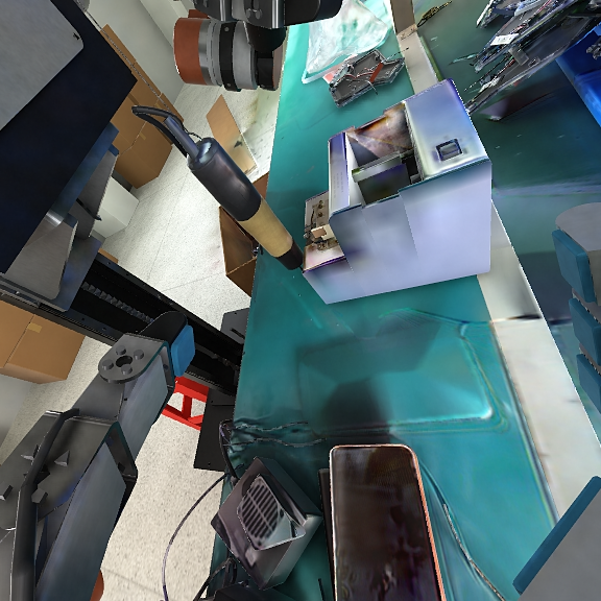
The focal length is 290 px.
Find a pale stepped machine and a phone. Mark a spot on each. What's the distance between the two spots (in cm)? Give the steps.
Pale stepped machine: at (359, 244), depth ≈ 29.7 cm
Phone: at (400, 525), depth ≈ 22.6 cm
Offset in the image plane ≈ 22.9 cm
Depth offset = 29.7 − 22.6 = 7.1 cm
Total distance = √(offset in the image plane² + depth offset²) = √(22.9² + 7.1²) = 24.0 cm
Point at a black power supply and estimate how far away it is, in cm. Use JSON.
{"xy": [272, 504], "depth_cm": 26.4}
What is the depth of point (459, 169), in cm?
21.9
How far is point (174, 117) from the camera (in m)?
0.250
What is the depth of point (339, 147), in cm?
31.4
